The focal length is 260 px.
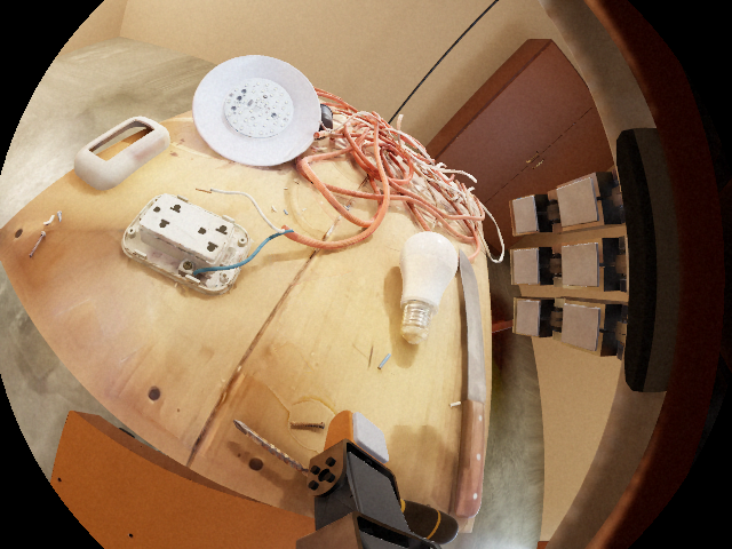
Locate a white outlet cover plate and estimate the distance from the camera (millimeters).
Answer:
[129, 160], 141 millimeters

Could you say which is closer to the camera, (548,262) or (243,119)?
(548,262)

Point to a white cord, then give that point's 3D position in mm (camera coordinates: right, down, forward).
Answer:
(453, 192), at (151, -141, 419)

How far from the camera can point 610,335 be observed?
101 millimetres

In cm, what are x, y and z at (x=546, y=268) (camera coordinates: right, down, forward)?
(13.4, -0.5, 16.2)

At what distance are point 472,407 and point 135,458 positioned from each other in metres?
0.574

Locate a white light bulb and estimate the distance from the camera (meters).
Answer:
[420, 271], 0.228 meters

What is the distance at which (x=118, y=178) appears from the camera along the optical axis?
0.135 metres

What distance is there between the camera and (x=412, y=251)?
23.7 cm

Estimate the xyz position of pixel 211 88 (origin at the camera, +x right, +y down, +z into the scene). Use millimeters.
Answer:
(-167, -200, 196)

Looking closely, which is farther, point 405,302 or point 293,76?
point 293,76

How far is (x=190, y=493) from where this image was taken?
0.937 ft

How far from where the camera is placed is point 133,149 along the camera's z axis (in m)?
0.143

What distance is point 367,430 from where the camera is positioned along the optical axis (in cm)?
11.0

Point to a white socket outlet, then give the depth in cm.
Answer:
(176, 223), 14.1 cm

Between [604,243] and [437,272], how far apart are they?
143 mm

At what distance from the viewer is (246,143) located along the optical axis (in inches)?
9.23

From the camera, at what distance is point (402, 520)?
65 mm

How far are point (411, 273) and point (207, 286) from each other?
0.167 metres

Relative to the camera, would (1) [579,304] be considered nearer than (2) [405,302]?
Yes

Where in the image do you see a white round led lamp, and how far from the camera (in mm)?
(272, 128), 247 mm

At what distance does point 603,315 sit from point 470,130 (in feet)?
6.369

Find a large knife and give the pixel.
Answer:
[474,445]
